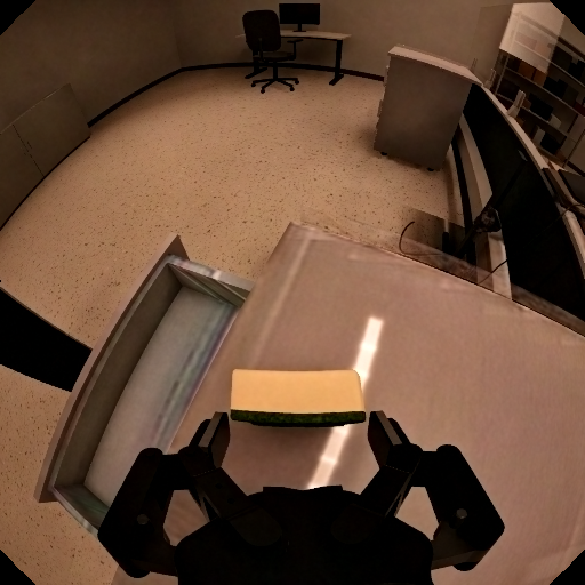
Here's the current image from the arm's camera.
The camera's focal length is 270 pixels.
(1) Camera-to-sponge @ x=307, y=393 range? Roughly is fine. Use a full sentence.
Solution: The distance between the lens and the sponge @ x=307, y=393 is 13 cm.
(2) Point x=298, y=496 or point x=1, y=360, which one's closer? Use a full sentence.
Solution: Of point x=1, y=360 and point x=298, y=496, the camera is closer to point x=298, y=496.
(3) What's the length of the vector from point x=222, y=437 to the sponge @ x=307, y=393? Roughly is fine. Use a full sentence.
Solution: The vector from point x=222, y=437 to the sponge @ x=307, y=393 has a length of 5 cm.
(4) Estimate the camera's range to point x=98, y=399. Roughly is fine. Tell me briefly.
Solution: Point x=98, y=399 has a depth from the camera of 36 cm.
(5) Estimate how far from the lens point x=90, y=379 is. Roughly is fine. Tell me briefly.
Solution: Point x=90, y=379 has a depth from the camera of 35 cm.
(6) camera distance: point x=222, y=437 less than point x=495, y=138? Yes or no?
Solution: yes
